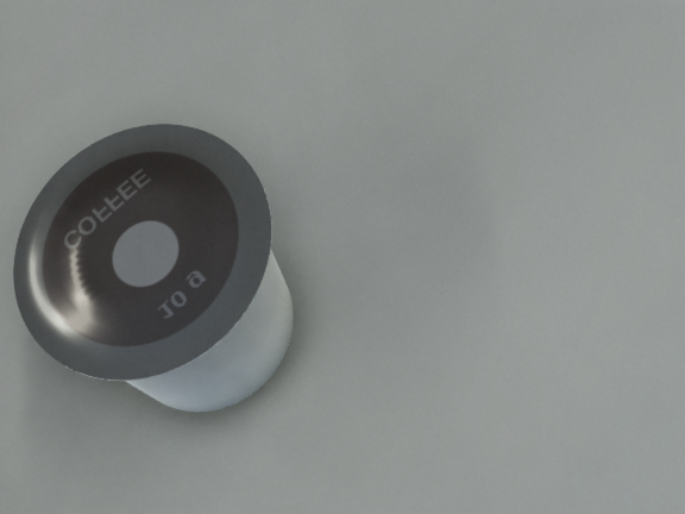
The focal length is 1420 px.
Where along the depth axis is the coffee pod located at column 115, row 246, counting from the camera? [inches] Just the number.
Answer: 10
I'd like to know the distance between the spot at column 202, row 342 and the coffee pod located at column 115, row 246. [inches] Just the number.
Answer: 1
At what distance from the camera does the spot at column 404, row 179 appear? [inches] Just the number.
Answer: 12
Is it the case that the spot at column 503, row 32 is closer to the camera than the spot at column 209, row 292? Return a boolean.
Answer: false
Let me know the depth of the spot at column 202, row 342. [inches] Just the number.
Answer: 10
